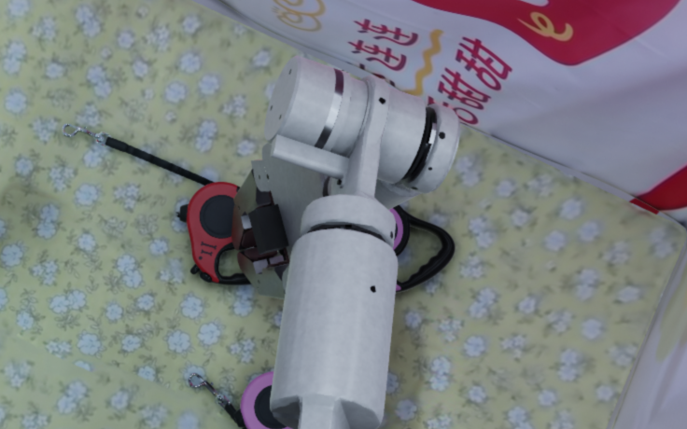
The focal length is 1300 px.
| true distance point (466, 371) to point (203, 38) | 0.5 metres |
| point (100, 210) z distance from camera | 1.4 metres |
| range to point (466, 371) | 1.4 metres |
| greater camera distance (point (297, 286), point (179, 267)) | Point (179, 267) |
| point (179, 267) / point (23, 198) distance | 0.2 metres |
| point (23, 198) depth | 1.4 metres |
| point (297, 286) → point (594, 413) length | 0.7 metres |
